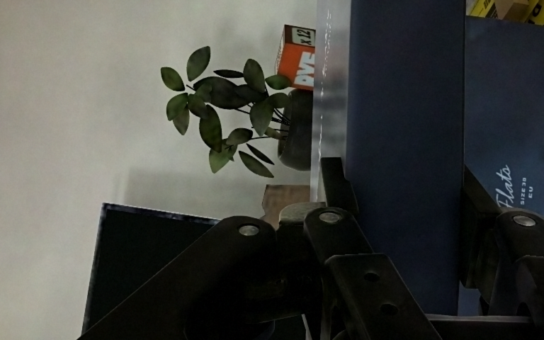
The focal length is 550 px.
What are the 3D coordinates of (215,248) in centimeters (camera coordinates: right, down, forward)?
(-1.1, 1.6, 11.0)

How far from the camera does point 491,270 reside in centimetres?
12.6

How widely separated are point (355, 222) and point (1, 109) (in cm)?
149.2

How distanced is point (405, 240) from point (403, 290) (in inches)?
2.20

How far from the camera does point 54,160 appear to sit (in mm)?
1431

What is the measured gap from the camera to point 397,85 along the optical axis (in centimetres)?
14.9

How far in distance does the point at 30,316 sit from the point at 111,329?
149.0cm

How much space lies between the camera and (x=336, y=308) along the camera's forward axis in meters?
0.099

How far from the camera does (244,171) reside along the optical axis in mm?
1488

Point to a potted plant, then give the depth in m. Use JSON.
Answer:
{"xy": [299, 112], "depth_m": 1.095}

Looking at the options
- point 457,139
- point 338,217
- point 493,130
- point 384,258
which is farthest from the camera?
point 493,130

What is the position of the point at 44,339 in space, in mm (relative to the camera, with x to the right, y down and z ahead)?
(-583, 434, 1412)

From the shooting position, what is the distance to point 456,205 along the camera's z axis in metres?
0.145

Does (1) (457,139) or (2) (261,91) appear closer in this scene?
(1) (457,139)

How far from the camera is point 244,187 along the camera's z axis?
1.487 metres

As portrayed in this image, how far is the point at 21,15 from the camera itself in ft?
4.706

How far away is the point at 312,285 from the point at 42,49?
1.487 metres
